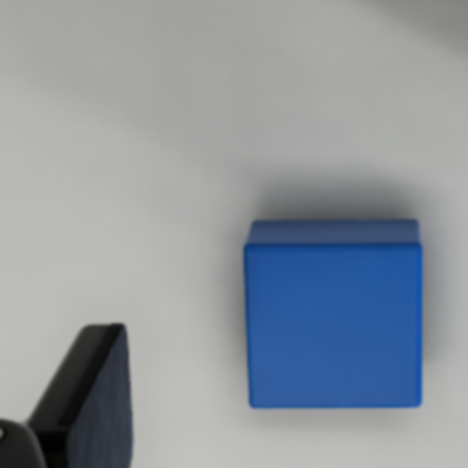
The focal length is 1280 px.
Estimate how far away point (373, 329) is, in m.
0.209
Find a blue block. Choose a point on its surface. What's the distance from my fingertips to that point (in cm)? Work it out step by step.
Where the fingertips would meet: pixel (318, 371), depth ≈ 18.8 cm
Blue block: pixel (361, 281), depth ≈ 20.7 cm
Ahead = object depth - fingertip depth = 20.7 - 18.8 = 1.9 cm
Right of the fingertips ≈ 0.6 cm
Down from the fingertips ≈ -1.2 cm
Distance = sqrt(ahead^2 + right^2 + down^2) = sqrt(1.9^2 + 0.6^2 + (-1.2)^2) = 2.3 cm
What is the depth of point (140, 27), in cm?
21.1
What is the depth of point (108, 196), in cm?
21.9
